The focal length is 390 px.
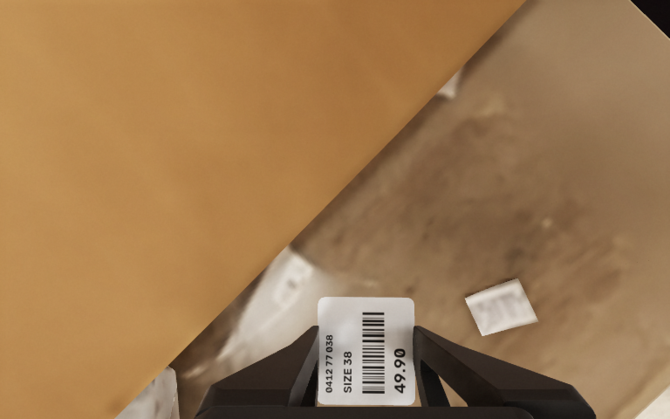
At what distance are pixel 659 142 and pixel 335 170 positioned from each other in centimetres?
26.6

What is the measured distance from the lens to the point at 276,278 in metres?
0.280

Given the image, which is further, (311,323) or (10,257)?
(311,323)

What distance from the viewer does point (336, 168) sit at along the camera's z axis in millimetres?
160

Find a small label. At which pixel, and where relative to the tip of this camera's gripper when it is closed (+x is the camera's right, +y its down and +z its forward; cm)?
(495, 305), offset (10.0, 1.4, 11.3)

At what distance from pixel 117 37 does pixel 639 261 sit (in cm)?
33.9

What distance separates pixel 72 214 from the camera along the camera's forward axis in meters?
0.140

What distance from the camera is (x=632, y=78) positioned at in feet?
0.934

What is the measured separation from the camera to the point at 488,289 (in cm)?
27.4

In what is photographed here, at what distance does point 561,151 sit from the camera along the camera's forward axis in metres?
0.282

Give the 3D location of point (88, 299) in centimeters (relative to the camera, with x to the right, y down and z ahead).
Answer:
(-9.1, 3.3, 14.4)

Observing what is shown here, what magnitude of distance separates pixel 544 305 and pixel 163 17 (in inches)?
11.25

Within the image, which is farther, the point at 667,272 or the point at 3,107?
the point at 667,272

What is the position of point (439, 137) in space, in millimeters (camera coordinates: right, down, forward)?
(76, -53, 284)

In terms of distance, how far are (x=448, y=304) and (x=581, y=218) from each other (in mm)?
114

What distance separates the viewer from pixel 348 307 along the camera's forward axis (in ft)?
0.527

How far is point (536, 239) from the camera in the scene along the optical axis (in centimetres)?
27.8
